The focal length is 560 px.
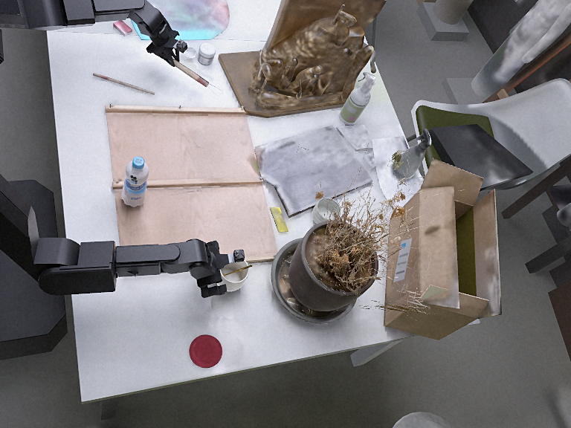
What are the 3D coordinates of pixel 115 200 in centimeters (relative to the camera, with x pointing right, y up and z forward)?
(-49.3, 3.8, 164.0)

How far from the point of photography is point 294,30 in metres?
1.932

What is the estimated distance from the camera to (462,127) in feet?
8.333

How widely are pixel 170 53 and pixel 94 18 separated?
0.838 feet

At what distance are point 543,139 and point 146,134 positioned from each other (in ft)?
5.775

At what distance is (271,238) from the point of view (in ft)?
5.683

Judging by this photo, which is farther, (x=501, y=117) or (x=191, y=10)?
(x=501, y=117)

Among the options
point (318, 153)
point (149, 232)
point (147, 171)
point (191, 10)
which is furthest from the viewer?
point (191, 10)

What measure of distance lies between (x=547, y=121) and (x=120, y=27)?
1847 mm

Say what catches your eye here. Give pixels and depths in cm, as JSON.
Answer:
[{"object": "brown sculpture", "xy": [271, 85], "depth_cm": 200.1}, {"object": "plastic bottle", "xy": [128, 195], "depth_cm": 158.7}, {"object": "plant pot", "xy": [314, 278], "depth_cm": 148.2}, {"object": "red round coaster", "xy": [206, 352], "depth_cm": 150.6}, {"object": "white sheet", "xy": [358, 134], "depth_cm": 202.1}]

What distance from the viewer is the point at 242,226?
5.657 ft

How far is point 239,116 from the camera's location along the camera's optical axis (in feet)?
6.316

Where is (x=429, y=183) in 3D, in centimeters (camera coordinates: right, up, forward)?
(43.9, 9.4, 172.4)

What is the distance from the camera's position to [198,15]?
2.087 meters

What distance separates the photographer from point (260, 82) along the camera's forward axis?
2.000 meters

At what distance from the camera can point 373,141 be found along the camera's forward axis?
2.052 m

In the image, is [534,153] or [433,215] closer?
[433,215]

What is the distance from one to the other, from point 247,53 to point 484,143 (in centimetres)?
113.7
